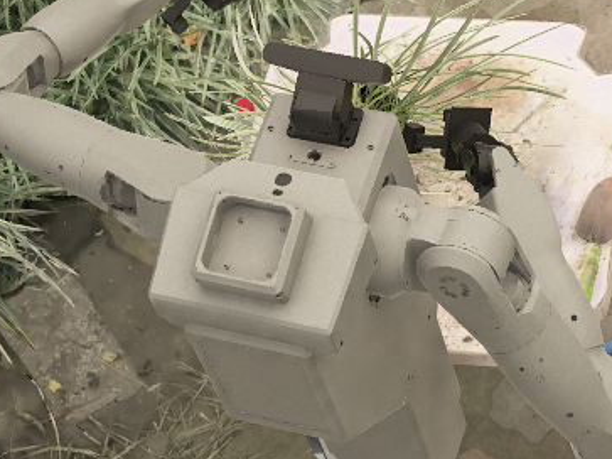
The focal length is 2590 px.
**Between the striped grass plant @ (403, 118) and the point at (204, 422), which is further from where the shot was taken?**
The farther one is the point at (204, 422).

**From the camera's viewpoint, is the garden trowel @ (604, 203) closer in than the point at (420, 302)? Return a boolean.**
false

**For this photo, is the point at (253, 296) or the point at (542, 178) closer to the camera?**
The point at (253, 296) is closer.

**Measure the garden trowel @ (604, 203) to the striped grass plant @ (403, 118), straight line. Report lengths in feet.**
About 1.3 ft apart.

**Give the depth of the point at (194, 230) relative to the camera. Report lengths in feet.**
That's 11.3 ft.

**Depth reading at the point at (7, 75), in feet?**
Approximately 12.8 ft.

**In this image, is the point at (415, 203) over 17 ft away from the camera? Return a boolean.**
false

